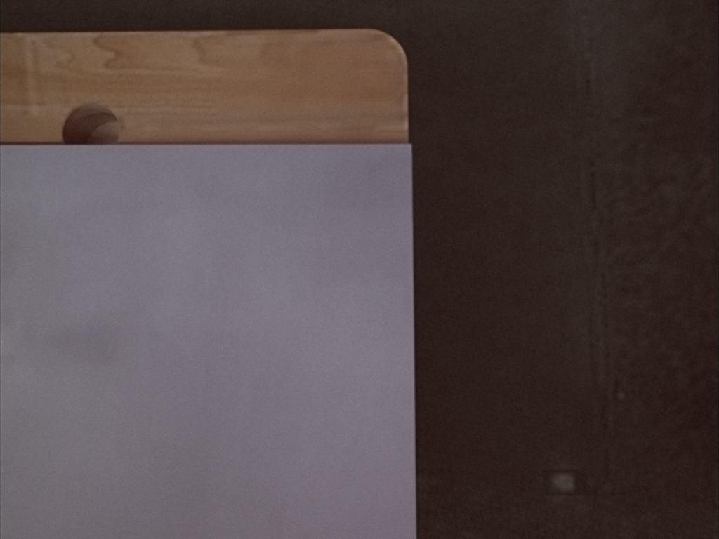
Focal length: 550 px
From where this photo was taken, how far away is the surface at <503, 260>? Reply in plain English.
Maybe 97.1 cm.
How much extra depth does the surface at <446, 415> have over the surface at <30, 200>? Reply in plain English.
My estimate is 53.5 cm.
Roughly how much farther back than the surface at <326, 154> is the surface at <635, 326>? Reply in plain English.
Approximately 54.7 cm.
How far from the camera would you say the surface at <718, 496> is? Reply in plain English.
It's about 91.9 cm away.
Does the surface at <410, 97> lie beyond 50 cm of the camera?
yes
